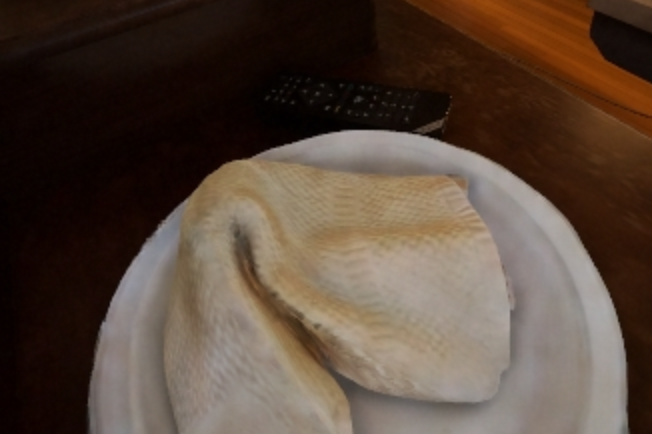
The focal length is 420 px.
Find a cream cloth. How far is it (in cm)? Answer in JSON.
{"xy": [323, 261], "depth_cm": 20.7}
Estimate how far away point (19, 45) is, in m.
0.274
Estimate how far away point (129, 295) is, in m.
0.231
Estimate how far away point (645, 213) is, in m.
0.280
